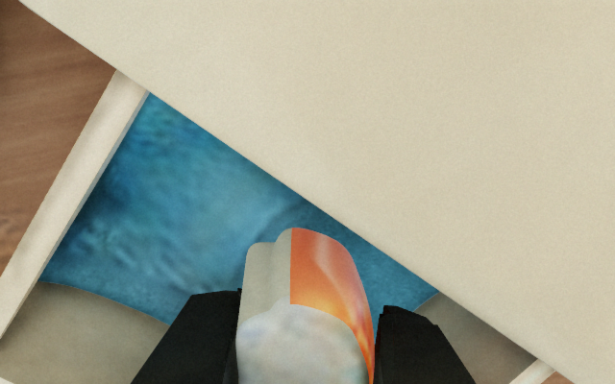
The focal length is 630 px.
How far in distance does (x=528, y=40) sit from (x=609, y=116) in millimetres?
18

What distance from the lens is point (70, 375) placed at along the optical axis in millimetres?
153

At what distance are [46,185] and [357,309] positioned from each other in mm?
139

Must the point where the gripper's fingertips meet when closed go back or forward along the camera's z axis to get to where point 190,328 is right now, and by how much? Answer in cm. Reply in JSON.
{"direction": "back", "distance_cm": 2.0}

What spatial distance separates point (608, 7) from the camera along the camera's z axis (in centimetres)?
8.7

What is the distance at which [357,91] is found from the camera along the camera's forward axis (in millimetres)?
93

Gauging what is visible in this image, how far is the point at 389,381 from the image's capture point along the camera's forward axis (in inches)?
4.31

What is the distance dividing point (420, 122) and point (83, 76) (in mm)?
137

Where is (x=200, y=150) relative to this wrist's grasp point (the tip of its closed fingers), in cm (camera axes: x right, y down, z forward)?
(-2.7, -4.2, 1.9)

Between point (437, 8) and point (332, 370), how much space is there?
0.222 feet

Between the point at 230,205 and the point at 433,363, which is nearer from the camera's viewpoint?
the point at 433,363

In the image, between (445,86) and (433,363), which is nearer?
(445,86)

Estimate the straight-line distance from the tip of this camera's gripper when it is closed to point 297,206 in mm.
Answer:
38

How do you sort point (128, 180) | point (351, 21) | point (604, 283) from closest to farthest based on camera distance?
1. point (351, 21)
2. point (604, 283)
3. point (128, 180)

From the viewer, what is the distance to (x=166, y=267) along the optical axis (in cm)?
17.8

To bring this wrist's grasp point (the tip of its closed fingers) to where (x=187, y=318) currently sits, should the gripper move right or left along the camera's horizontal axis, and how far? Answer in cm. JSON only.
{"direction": "left", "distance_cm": 2.4}

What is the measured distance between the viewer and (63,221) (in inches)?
4.80

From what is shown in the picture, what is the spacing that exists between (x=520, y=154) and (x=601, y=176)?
0.014 meters

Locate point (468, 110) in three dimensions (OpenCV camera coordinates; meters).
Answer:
(0.024, -0.012, 0.094)

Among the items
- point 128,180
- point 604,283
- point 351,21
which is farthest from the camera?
point 128,180

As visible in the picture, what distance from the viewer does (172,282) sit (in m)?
0.179

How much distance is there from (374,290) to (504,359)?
47 millimetres

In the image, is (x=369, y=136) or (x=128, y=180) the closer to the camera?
(x=369, y=136)

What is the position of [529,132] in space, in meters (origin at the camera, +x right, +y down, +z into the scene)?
(0.034, -0.009, 0.095)

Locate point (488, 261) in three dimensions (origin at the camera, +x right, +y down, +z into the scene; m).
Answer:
(0.031, 0.012, 0.106)

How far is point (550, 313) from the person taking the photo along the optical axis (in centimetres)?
11.2

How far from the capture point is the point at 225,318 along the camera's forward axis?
12.5 centimetres
